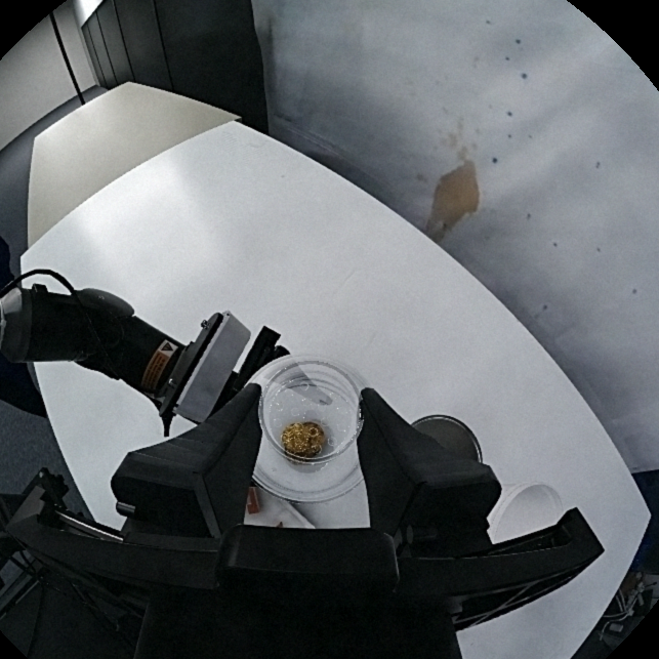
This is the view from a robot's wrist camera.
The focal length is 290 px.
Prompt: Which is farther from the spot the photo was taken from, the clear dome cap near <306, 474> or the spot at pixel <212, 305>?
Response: the spot at pixel <212, 305>

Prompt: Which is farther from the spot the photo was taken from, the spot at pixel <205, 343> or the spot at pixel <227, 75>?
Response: the spot at pixel <227, 75>

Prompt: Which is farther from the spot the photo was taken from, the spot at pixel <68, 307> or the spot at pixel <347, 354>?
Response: the spot at pixel <347, 354>

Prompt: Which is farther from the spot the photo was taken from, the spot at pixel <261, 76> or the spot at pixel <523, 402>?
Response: the spot at pixel <261, 76>

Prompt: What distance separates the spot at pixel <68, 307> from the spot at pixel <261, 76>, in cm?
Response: 144.0 cm

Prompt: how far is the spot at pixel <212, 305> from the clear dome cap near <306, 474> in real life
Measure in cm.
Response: 34.9 cm

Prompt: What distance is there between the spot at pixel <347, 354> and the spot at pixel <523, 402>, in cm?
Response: 28.7 cm

